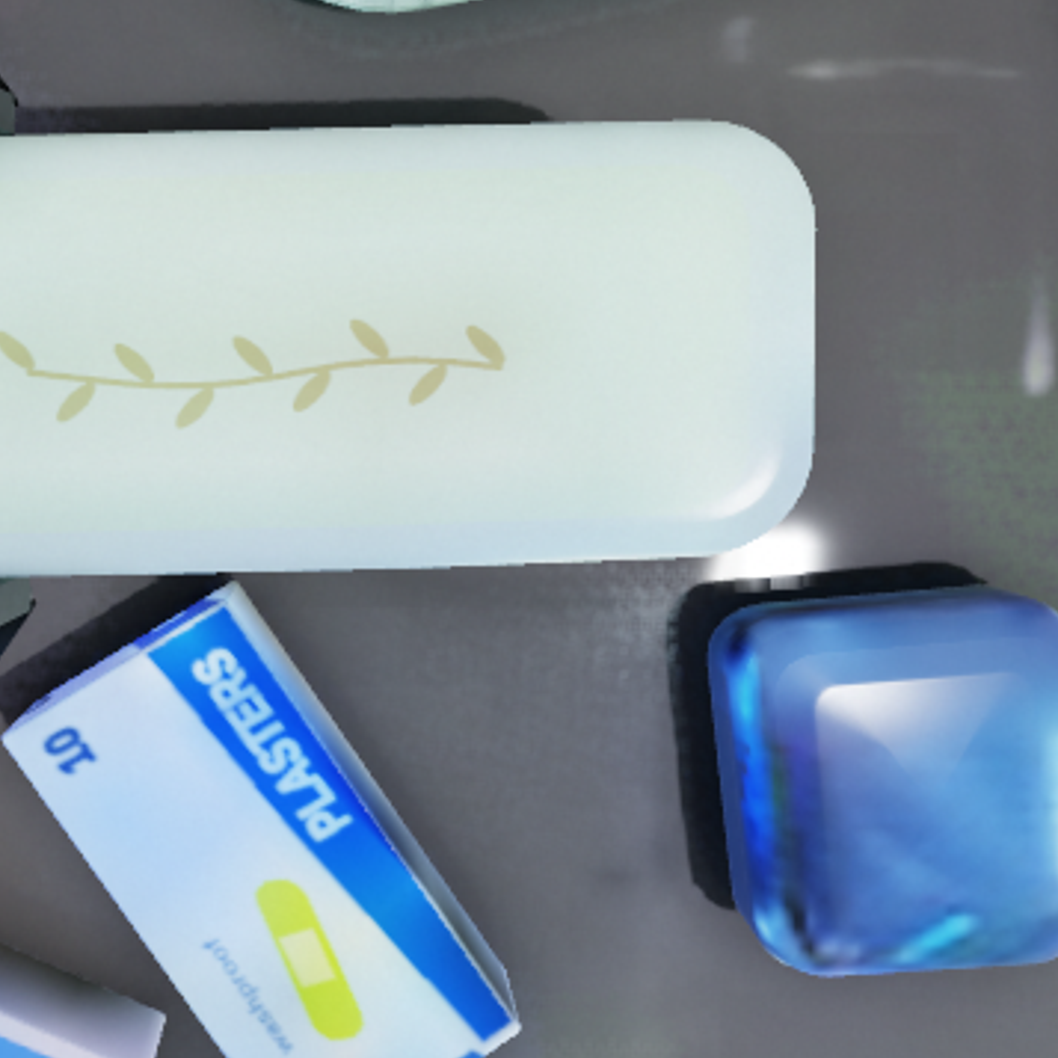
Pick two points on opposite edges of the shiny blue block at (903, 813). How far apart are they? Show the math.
Actual size ≈ 6.8 cm
Opposite edges: (890, 592), (913, 971)
Size in the image = √((913 - 890)² + (971 - 592)²) = 380 px
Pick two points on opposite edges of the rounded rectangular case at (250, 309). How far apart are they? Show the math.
Actual size ≈ 6.3 cm
Opposite edges: (246, 130), (256, 571)
Size in the image = √((256 - 246)² + (571 - 130)²) = 441 px
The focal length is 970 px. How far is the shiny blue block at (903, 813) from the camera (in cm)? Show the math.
Distance = focal length × actual size / size in the image = 970 × 6.8 / 380 = 17.4 cm
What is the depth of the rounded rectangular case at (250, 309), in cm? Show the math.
Distance = focal length × actual size / size in the image = 970 × 6.3 / 441 = 13.9 cm
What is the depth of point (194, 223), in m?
0.135
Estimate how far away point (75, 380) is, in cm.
13.6
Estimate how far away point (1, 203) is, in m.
0.134
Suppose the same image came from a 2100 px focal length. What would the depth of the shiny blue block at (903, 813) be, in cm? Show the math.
Distance = focal length × actual size / size in the image = 2100 × 6.8 / 380 = 37.6 cm
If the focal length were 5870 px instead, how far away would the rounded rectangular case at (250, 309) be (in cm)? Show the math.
Distance = focal length × actual size / size in the image = 5870 × 6.3 / 441 = 83.9 cm
